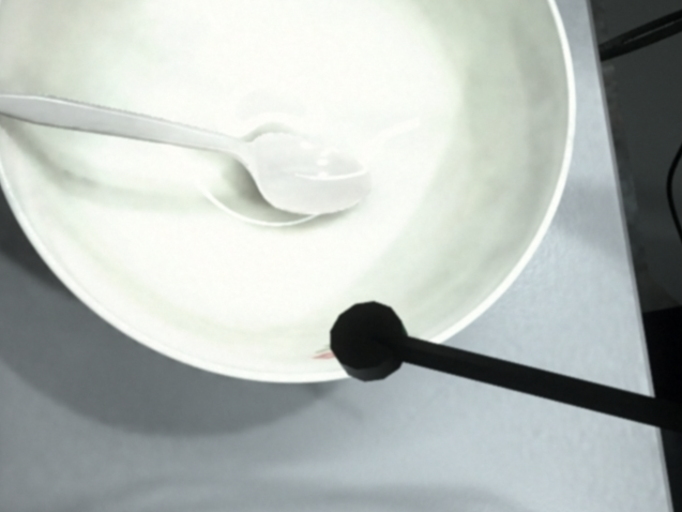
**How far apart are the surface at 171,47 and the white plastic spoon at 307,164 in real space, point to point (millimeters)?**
64 mm

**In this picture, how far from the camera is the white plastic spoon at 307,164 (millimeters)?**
324 mm

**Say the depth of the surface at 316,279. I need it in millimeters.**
313 mm

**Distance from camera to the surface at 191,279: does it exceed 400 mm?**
no

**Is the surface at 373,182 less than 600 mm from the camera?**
yes

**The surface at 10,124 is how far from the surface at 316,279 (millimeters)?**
113 mm

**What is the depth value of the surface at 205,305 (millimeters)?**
296 mm

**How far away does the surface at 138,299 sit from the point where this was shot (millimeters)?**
279 mm

